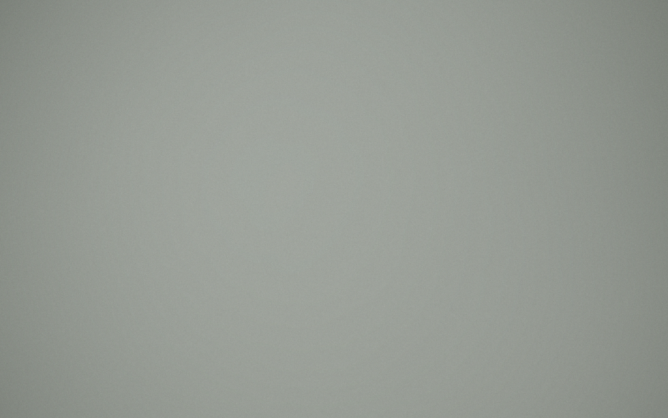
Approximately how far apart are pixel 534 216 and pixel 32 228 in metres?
0.21

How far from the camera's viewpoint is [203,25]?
0.79 meters

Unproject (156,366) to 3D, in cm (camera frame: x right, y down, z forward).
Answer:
(-6.5, 5.8, 83.7)

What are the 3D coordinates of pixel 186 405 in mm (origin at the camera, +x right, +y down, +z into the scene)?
(-55, 74, 851)

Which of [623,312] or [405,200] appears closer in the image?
[405,200]

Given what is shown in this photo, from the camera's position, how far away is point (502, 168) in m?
0.88

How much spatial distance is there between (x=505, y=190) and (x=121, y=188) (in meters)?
0.16

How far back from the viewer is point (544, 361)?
929mm

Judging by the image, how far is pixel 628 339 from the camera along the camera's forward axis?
94.6 centimetres

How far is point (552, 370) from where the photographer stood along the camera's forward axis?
3.062 ft

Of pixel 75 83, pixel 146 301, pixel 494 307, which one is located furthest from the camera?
pixel 494 307

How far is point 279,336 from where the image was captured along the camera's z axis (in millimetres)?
859

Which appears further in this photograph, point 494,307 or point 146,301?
point 494,307

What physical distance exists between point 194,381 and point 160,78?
0.13 m

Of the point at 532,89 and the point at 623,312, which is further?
the point at 623,312

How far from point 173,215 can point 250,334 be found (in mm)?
64

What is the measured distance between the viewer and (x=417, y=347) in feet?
2.93

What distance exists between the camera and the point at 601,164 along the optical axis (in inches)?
35.41

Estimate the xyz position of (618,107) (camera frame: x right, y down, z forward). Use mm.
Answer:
(112, -40, 891)

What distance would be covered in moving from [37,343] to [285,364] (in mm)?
105

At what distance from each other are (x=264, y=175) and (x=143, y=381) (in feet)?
0.29

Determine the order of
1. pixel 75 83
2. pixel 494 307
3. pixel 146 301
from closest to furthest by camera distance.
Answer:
pixel 75 83, pixel 146 301, pixel 494 307

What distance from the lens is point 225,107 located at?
80.5 cm
